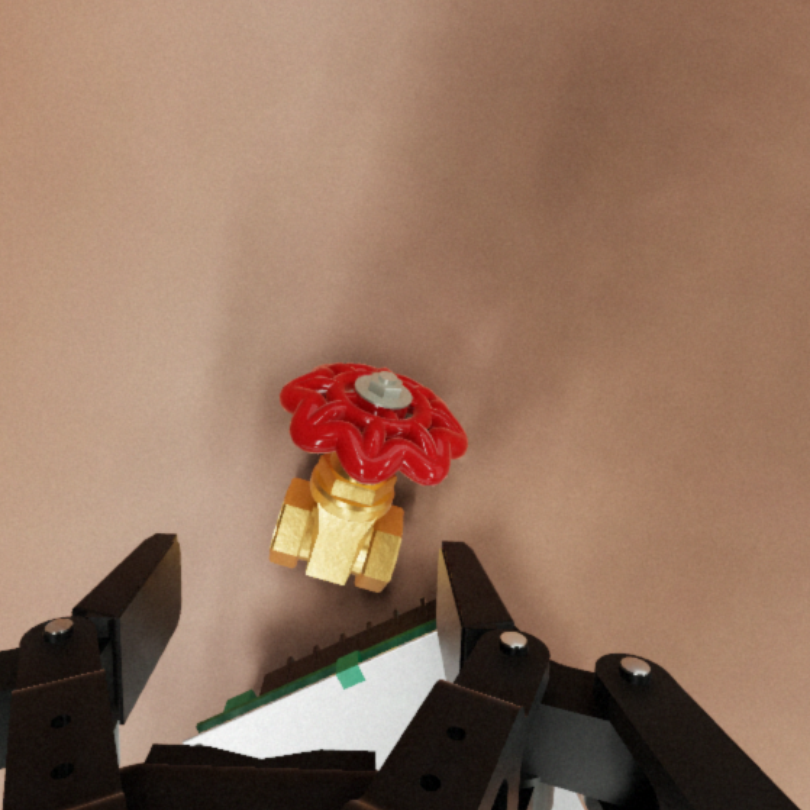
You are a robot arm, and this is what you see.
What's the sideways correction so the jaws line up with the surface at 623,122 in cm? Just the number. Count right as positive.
9.3
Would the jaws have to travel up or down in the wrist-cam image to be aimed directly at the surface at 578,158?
up
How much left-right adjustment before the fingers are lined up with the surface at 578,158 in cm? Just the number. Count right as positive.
8.0
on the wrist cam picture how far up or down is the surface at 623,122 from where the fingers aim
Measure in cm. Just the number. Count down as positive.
-12.0
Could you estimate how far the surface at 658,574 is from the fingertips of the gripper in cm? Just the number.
12.8
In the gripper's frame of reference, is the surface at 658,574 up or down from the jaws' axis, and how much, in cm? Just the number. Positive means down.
2.7
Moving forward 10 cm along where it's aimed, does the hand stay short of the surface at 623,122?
No
